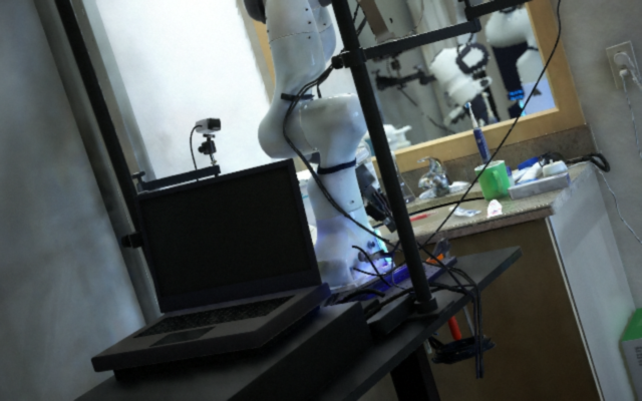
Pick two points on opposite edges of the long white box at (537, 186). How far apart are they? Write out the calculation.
Physical size: about 15.1 cm
Endpoints: (508, 194), (569, 179)
Size in the image = sqrt((569 - 508)^2 + (194 - 179)^2) = 63 px
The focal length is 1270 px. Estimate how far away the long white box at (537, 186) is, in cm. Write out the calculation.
Distance from the camera = focal length * physical size / size in the image = 1270 * 15.1 / 63 = 304.4 cm
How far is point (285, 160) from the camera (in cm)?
233.5
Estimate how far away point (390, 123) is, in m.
3.625
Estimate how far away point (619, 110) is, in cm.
336.3
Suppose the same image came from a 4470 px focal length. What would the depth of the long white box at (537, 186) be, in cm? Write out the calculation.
Distance from the camera = focal length * physical size / size in the image = 4470 * 15.1 / 63 = 1071.4 cm
